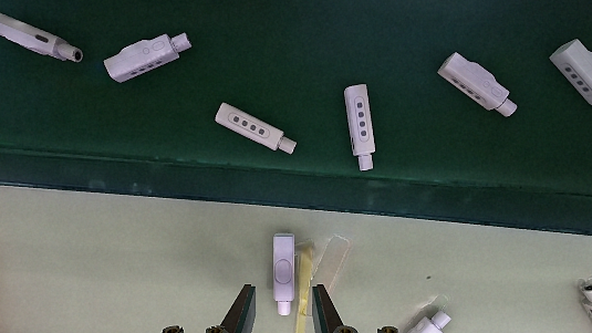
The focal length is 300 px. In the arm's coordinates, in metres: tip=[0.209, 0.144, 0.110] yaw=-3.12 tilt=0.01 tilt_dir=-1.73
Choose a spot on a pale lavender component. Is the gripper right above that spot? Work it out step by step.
Pale lavender component: pixel (283, 267)
Going straight down, the gripper lands at: (284, 293)
Gap right in the picture: about -0.001 m
Gap up in the picture: about 0.019 m
Picture right, in the arm's axes = (cos(yaw), sin(yaw)) = (cos(-3.12), sin(-3.12)) = (-1.000, -0.022)
Picture up, in the arm's axes = (-sin(yaw), cos(yaw)) = (0.022, -1.000)
Move = gap right * picture right + gap up * picture up = -0.001 * (-1.000, -0.022) + 0.019 * (0.022, -1.000) = (0.001, -0.019) m
Target = tip + move = (0.209, 0.144) + (0.001, -0.019) = (0.210, 0.125) m
Length of the move = sqrt(0.001^2 + (-0.019)^2) = 0.019 m
Lined up (within 0.02 m)? 0.019 < 0.02, so yes
